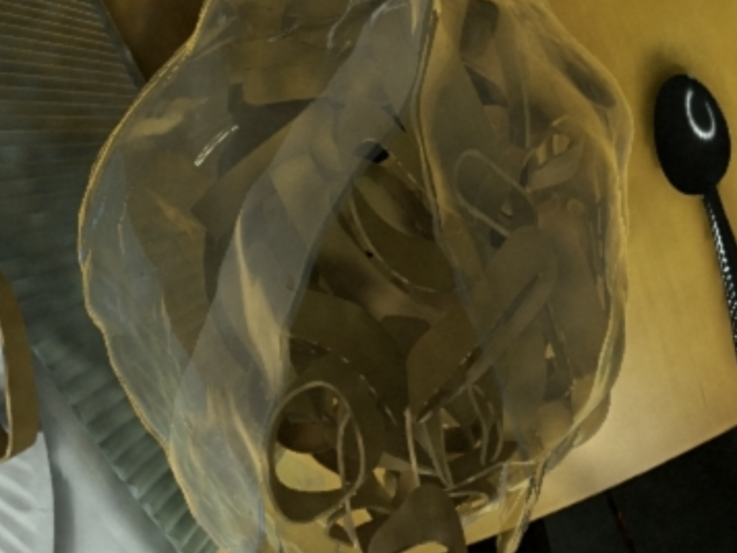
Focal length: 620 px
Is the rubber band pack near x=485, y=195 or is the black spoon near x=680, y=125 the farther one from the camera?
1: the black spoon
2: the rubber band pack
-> 1
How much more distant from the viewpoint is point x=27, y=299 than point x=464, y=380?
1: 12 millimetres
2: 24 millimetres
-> 2
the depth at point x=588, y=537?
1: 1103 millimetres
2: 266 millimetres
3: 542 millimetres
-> 1
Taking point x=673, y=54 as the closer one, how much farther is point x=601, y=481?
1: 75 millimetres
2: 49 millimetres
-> 2
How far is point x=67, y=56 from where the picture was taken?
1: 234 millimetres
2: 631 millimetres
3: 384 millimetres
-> 1
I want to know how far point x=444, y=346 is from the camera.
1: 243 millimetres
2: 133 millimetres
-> 2
